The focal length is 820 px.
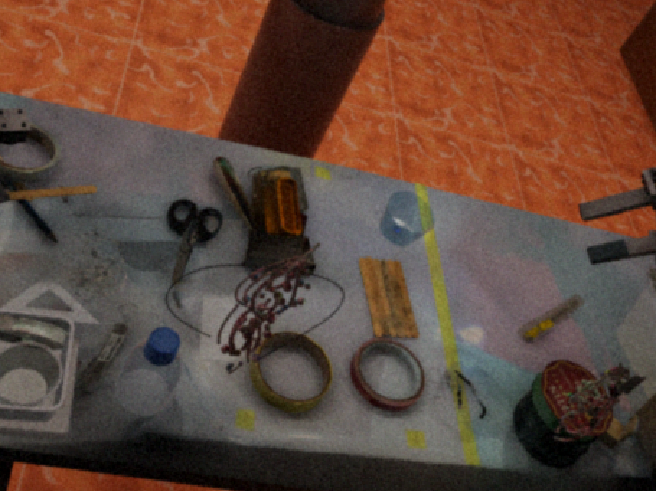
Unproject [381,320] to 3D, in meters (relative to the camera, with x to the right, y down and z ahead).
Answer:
(0.063, 0.086, 0.975)

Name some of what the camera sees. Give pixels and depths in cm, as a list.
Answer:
- popsicle stick panel (388, 295): 100.3 cm

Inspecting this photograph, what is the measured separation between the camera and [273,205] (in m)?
1.011

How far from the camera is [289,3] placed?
3.952ft

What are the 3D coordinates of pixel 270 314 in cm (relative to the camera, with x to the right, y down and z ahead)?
(-4.5, 5.4, 66.4)

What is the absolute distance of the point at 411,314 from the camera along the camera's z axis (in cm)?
99.7

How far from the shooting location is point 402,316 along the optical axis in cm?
99.1

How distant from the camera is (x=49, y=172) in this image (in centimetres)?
91.7

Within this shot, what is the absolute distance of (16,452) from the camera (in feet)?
2.453

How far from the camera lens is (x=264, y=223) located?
3.239 feet

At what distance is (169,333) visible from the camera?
75.5cm
